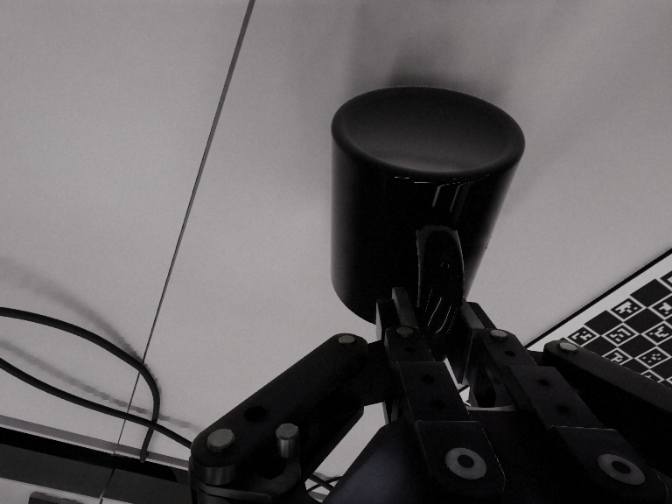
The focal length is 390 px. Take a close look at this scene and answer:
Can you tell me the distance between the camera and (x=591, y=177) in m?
0.248

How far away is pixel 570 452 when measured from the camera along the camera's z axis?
70 mm

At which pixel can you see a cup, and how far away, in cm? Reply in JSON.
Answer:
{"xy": [402, 215], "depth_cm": 15.4}

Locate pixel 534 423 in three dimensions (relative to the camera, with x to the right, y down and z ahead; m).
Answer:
(0.042, 0.036, 0.084)

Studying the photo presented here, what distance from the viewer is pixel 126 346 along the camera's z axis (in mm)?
372

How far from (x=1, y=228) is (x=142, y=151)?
0.140m

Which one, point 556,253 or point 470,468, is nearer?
point 470,468

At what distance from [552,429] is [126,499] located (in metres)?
0.703

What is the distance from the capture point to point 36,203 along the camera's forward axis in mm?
277

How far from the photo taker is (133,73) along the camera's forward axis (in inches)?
8.71

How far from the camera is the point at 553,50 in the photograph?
0.673 ft

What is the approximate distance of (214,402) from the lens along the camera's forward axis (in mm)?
426

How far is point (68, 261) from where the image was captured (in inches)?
12.18

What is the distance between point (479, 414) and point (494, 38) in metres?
0.192

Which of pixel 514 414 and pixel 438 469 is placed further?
pixel 514 414

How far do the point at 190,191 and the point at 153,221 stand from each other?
41 mm

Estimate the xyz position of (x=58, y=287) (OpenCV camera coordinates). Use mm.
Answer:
(-231, 29, 328)
